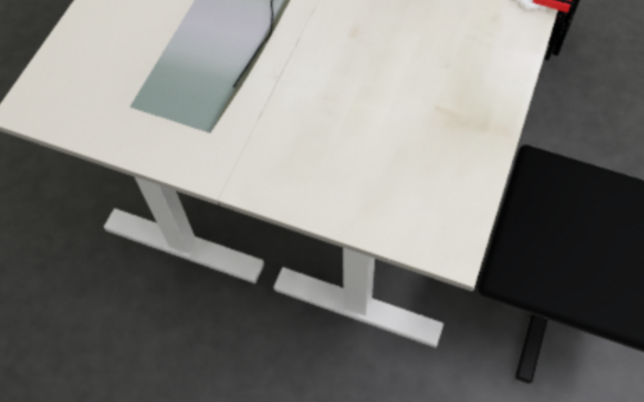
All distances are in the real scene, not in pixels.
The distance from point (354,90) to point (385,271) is 0.76 meters.
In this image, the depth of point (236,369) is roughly 2.27 meters.
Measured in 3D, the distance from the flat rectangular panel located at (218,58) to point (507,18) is 0.71 meters.
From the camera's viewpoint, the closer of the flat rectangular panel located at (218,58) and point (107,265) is the flat rectangular panel located at (218,58).
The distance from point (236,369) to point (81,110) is 0.89 meters.
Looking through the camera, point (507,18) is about 1.88 meters away.
